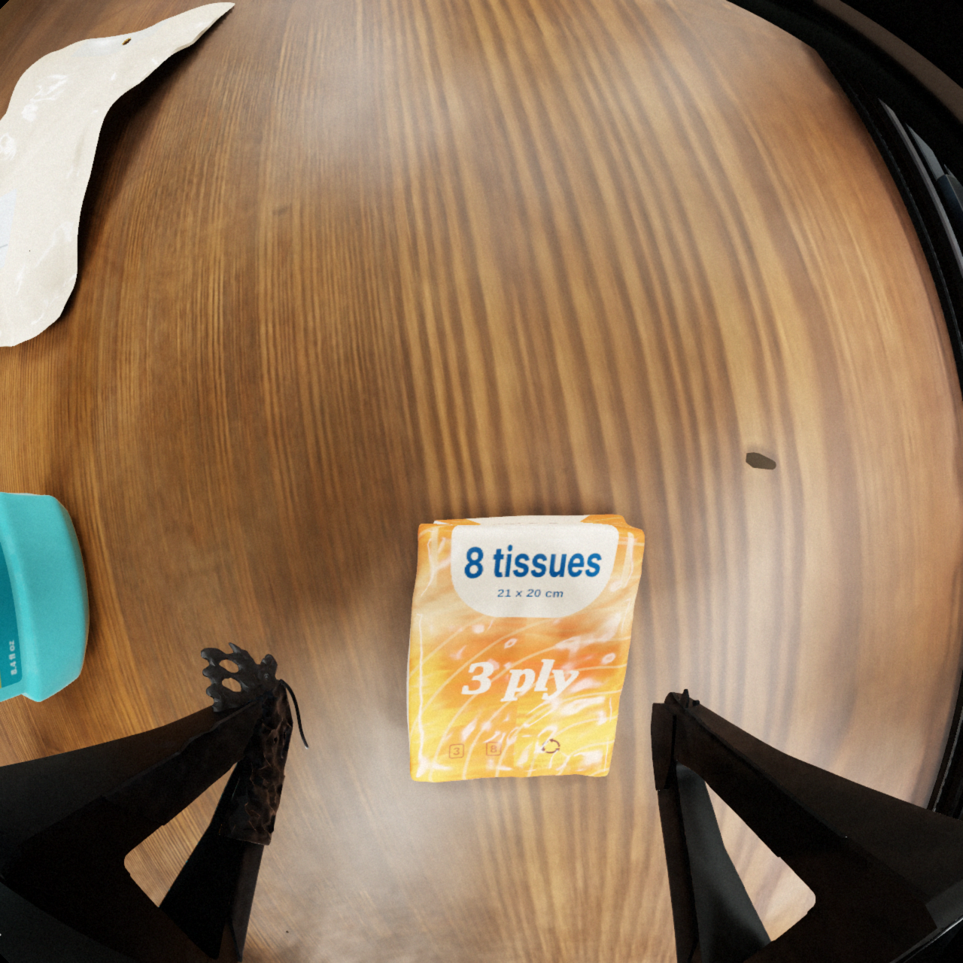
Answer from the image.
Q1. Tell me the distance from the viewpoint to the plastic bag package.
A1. 10.4 centimeters

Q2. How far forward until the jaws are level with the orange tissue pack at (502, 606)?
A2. 2.2 centimeters

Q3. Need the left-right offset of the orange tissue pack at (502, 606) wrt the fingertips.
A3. Right: 0.7 centimeters

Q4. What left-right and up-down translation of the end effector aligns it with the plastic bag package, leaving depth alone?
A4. Left: 17.5 centimeters; up: 15.4 centimeters

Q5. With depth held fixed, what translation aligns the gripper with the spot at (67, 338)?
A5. Left: 16.9 centimeters; up: 9.6 centimeters

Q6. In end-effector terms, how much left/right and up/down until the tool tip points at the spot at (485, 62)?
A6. Right: 0.3 centimeters; up: 19.5 centimeters

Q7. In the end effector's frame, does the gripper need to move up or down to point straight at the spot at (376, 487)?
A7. Up

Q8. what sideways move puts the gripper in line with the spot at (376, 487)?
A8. Left: 2.8 centimeters

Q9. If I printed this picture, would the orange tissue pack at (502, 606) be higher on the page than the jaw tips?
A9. Yes

